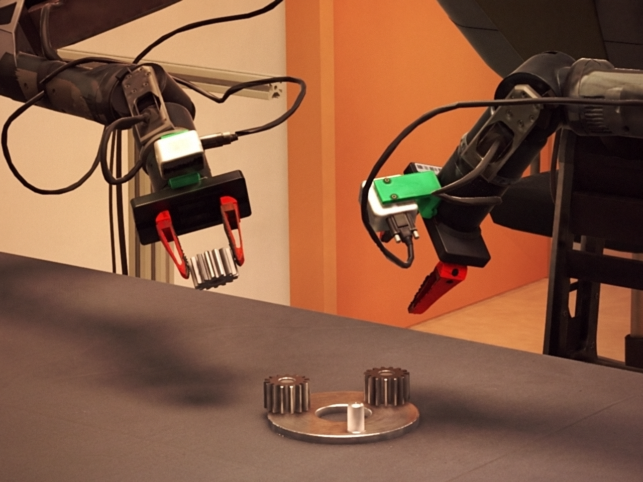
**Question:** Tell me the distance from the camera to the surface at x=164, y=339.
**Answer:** about 2.51 m

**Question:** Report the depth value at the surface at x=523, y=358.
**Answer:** about 2.42 m

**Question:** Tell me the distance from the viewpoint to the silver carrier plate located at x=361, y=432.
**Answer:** about 2.17 m

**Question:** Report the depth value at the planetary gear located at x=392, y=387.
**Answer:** about 2.24 m

